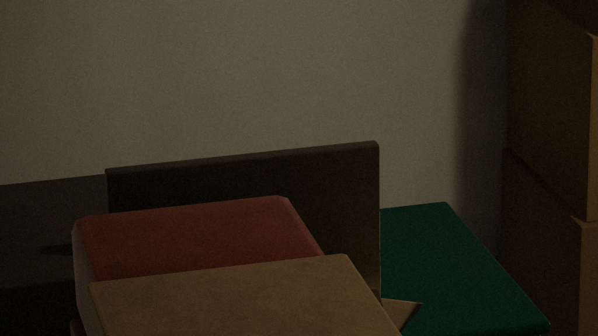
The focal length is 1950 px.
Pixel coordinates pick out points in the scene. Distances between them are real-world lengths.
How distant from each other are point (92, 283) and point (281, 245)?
0.820 ft

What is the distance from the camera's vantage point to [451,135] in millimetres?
3981

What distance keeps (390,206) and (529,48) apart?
17.98 inches

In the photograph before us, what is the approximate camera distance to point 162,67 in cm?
378.0

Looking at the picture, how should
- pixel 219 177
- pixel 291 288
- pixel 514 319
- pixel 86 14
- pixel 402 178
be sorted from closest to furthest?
pixel 291 288, pixel 219 177, pixel 514 319, pixel 86 14, pixel 402 178

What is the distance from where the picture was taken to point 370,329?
6.857 ft

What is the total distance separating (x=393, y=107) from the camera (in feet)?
12.89

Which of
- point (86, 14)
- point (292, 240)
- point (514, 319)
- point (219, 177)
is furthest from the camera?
point (86, 14)

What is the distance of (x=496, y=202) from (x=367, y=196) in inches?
56.25

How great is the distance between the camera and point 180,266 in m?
2.29

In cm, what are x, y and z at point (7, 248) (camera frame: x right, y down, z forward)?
(-39.7, 11.0, 265.3)

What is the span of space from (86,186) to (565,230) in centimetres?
115.1

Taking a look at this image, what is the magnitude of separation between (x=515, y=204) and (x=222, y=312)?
187.2 centimetres

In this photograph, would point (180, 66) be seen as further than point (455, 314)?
Yes

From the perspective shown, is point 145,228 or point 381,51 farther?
point 381,51

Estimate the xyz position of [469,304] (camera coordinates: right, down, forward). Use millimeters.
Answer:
(278, 223, 3173)

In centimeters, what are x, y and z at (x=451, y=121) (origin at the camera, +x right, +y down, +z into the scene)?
(31.0, -9.5, 397.0)

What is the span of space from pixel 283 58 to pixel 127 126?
33.6 centimetres

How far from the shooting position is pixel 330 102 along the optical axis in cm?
389.1

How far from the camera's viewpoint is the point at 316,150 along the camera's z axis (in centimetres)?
263.0

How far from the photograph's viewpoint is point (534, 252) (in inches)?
151.65

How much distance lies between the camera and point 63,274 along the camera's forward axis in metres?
2.56

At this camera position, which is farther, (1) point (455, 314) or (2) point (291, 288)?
(1) point (455, 314)
